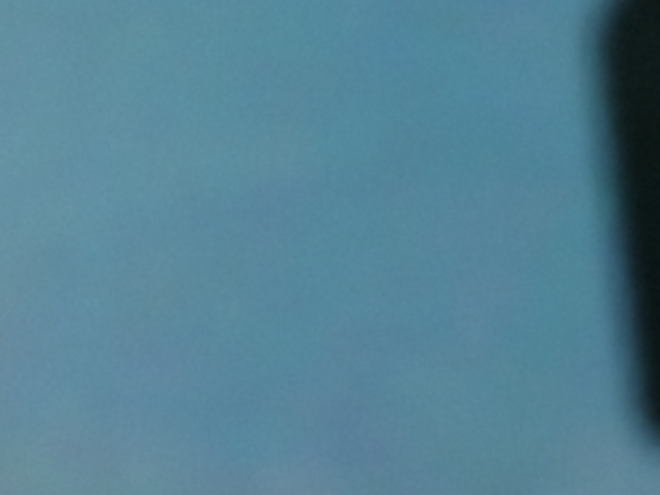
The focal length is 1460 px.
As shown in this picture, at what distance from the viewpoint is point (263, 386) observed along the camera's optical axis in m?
0.07

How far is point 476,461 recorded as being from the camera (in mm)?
73

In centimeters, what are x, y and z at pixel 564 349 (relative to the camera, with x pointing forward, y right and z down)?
(7.3, 1.1, 0.5)

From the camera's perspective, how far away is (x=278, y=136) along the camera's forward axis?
0.07 metres

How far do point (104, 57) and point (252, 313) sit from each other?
14 millimetres

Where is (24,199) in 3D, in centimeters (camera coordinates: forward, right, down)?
(7.0, -1.5, -0.2)

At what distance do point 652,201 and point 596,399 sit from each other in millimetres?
10

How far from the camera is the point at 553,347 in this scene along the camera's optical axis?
7.3 cm

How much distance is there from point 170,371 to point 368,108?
0.02m

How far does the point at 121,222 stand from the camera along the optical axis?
0.07 meters

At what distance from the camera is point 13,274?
0.07 m

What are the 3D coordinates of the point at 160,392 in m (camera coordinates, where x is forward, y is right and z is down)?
(0.071, -0.008, 0.007)

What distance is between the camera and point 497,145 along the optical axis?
0.07 meters

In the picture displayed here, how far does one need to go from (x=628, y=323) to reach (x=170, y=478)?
24mm

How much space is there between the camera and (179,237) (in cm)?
7.1

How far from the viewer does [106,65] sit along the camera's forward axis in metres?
0.07
